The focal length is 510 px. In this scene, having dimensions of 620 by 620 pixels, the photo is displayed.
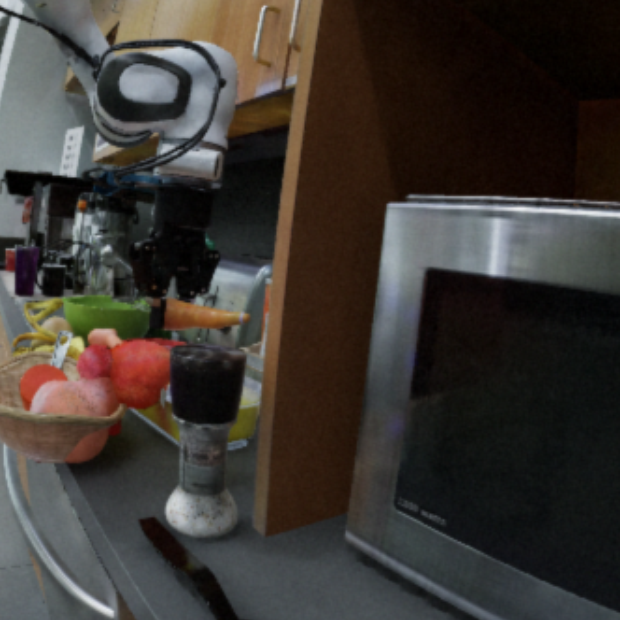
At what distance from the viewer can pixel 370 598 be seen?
12.48 inches

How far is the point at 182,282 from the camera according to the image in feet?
2.075

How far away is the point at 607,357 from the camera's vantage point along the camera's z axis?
22.3 centimetres

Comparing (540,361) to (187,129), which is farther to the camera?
(187,129)

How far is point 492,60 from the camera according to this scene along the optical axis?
0.481 metres

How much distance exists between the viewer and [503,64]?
0.495 m

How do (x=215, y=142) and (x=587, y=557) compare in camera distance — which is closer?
(x=587, y=557)

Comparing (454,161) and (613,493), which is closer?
(613,493)

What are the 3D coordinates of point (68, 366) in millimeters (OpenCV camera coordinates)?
(-306, 73, 593)

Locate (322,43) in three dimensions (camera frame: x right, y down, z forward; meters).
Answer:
(0.007, -0.201, 0.348)

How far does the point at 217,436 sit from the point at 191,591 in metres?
0.119

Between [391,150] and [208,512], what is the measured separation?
331mm

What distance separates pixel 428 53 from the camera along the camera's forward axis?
1.375 ft

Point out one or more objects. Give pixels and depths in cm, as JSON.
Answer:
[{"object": "brown wicker basket", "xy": [8, 415], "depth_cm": 39.0}, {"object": "orange carrot", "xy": [172, 322], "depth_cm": 59.7}]

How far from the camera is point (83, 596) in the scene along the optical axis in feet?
1.212

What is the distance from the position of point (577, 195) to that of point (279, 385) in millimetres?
528

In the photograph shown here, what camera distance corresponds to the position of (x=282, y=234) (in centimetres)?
37.0

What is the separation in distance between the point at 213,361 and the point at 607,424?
25.7 cm
